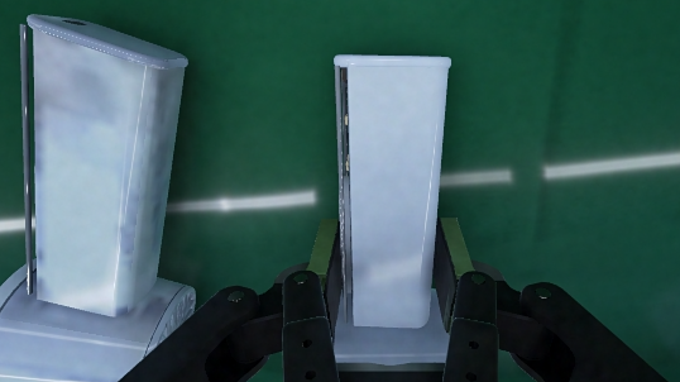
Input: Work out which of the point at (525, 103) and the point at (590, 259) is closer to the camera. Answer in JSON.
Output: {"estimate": "point at (525, 103)"}
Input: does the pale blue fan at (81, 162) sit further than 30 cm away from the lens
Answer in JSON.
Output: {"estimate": false}
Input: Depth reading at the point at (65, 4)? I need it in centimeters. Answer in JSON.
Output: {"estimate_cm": 14.2}
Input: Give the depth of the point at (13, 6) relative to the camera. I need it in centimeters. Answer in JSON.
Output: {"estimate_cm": 14.4}
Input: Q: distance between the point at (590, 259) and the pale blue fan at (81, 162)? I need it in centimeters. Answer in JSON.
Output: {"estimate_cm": 21.7}
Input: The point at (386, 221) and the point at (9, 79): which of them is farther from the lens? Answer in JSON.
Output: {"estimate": "point at (9, 79)"}
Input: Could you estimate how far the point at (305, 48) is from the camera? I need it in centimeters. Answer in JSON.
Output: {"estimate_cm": 13.8}
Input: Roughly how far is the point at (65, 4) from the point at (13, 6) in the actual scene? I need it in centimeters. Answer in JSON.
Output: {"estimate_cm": 1.8}
